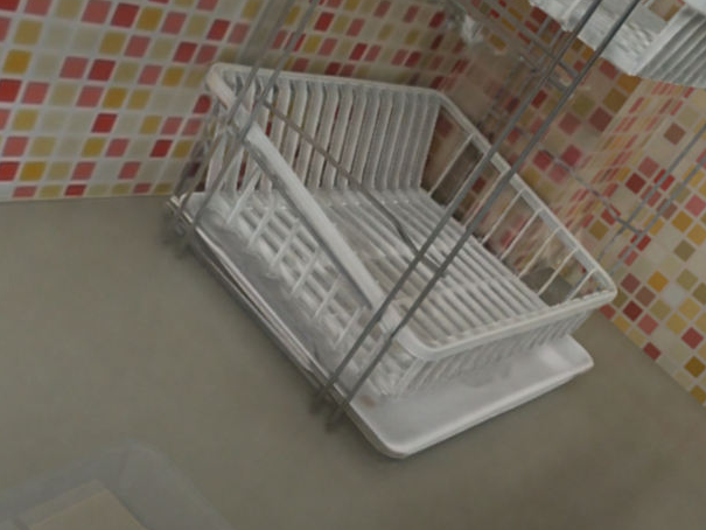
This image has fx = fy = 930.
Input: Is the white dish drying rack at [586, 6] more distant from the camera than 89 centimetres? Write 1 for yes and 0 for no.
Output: 0
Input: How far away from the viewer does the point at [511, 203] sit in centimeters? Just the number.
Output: 103.8
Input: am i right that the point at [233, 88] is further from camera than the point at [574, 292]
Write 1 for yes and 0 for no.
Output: 0
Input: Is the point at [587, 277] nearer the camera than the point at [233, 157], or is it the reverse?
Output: point at [233, 157]
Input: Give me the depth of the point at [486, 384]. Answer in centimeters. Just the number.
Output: 88.2
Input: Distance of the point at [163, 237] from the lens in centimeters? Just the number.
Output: 82.7
